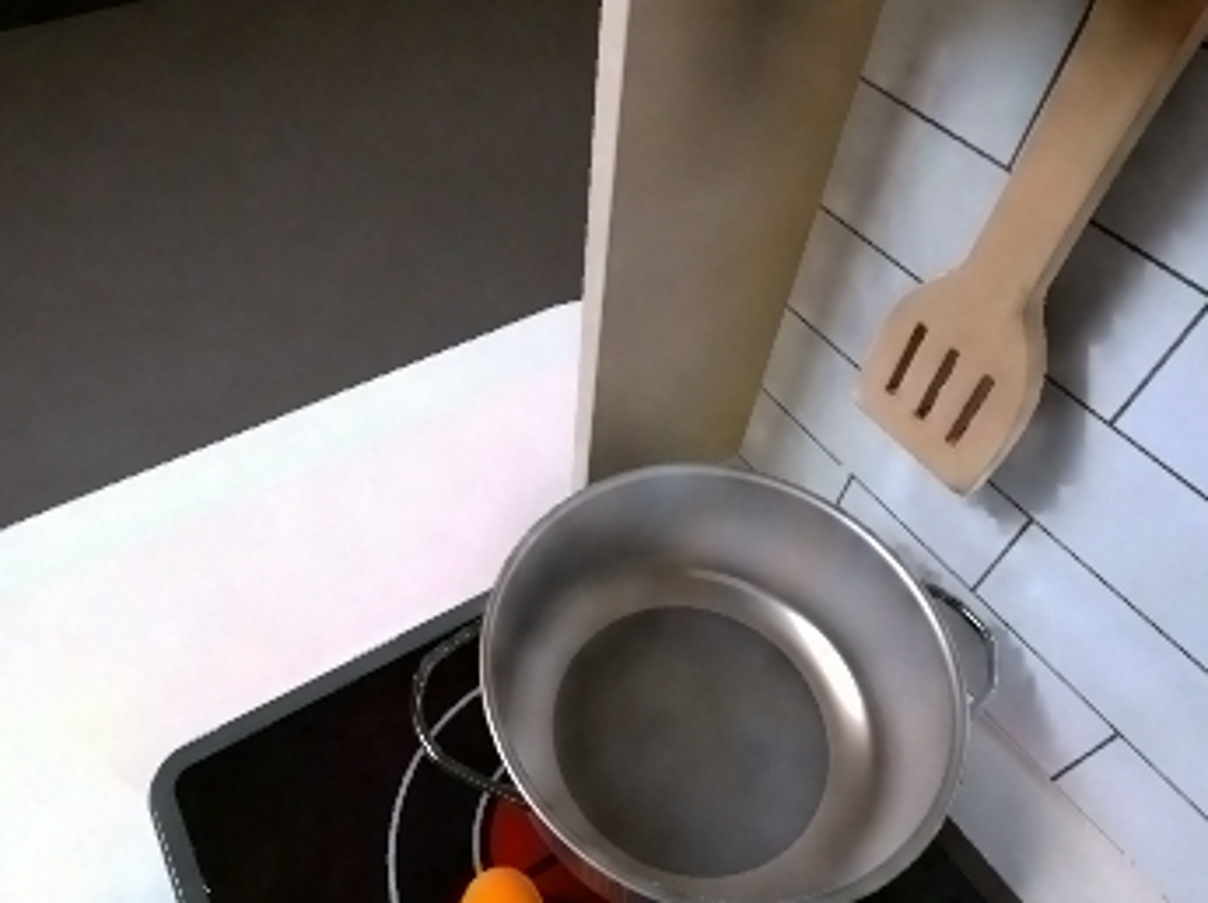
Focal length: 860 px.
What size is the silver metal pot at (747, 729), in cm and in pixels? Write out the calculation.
True size ≈ 11.9 cm
Opposite edges: (518, 539), (916, 858)
Size in the image = √((916 - 518)² + (858 - 539)²) = 510 px
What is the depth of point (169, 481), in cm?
31.7
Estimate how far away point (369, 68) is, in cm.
161.5
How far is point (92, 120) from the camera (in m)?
1.487
